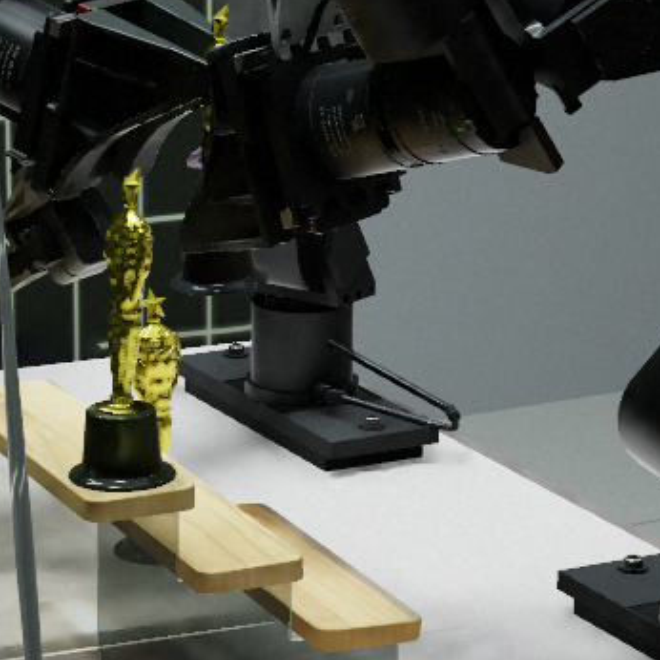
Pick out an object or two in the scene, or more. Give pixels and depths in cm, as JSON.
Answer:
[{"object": "gold trophy", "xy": [218, 264], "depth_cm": 182.1}]

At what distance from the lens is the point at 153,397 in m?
1.968

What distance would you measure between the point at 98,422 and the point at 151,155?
0.277m

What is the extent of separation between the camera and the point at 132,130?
1.876m

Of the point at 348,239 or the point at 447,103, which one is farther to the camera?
the point at 348,239

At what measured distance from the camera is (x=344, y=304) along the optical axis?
2174 millimetres

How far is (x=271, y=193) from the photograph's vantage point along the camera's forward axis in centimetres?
176.0

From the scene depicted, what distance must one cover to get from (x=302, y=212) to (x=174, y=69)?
0.358 feet

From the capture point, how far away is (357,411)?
218.2 centimetres

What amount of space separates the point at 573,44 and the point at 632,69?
0.125ft

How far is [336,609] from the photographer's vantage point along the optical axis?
1731 millimetres

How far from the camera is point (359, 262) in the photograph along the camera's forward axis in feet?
7.118

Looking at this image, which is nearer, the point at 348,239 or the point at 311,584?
the point at 311,584

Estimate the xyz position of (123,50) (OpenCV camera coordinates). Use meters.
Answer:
(-0.104, -0.140, 1.815)

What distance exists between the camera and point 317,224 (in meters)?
1.756

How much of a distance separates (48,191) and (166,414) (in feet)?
0.603

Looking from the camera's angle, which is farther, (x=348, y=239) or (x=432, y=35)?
(x=348, y=239)

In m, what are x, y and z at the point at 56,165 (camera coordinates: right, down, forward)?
(-0.139, -0.084, 1.841)
